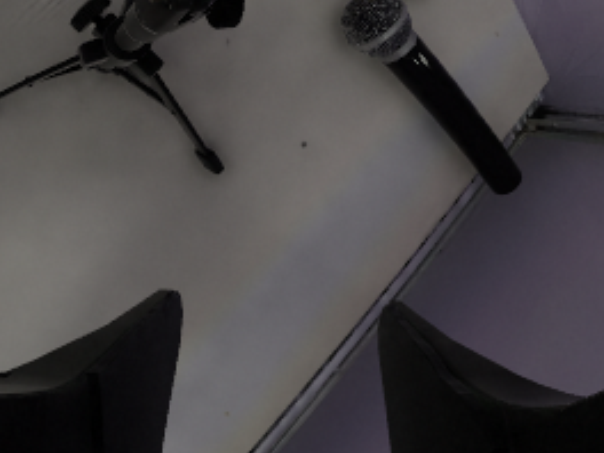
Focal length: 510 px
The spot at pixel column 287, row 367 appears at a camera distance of 16.0 in.
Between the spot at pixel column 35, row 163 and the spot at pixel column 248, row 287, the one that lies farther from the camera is the spot at pixel column 248, row 287.
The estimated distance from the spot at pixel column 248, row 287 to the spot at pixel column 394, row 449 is 10.4 in.
